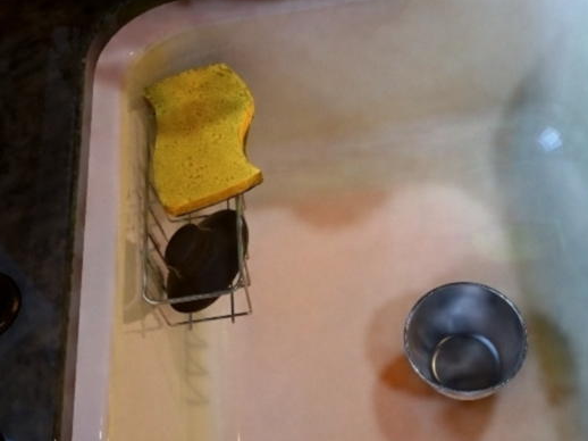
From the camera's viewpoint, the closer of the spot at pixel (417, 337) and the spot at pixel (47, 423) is the spot at pixel (47, 423).
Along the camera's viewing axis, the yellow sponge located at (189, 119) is 26.2 in out.
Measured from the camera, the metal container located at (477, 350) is 27.8 in away.
